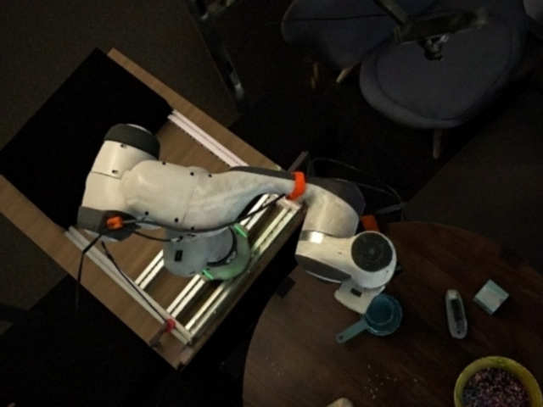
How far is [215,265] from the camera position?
5.582 feet

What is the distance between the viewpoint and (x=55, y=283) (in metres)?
2.849

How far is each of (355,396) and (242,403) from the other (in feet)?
3.876

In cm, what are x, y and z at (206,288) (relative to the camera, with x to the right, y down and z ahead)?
(-18.2, 23.8, 184.7)

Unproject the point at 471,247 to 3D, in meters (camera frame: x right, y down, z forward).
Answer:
(0.460, 0.101, 1.522)

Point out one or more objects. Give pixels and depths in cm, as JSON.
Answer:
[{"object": "scrub brush", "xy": [452, 311], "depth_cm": 146.1}, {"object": "colourful beads", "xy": [501, 378], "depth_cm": 139.8}, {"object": "pale blue box", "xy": [490, 300], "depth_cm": 141.5}, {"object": "yellow bowl", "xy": [494, 363], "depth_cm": 140.0}]

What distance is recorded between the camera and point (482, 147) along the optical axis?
231.7 cm

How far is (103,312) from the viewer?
2.769 meters

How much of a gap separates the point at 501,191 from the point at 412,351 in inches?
38.86

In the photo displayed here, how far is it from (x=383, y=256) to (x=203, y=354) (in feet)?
5.502

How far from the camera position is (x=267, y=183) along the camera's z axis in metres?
1.164

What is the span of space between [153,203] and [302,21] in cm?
122.1

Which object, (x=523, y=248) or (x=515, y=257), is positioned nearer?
(x=515, y=257)

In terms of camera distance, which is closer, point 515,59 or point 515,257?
point 515,257

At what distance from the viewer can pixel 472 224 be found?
2240 millimetres

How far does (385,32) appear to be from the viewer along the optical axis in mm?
2376

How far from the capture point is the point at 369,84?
2354mm
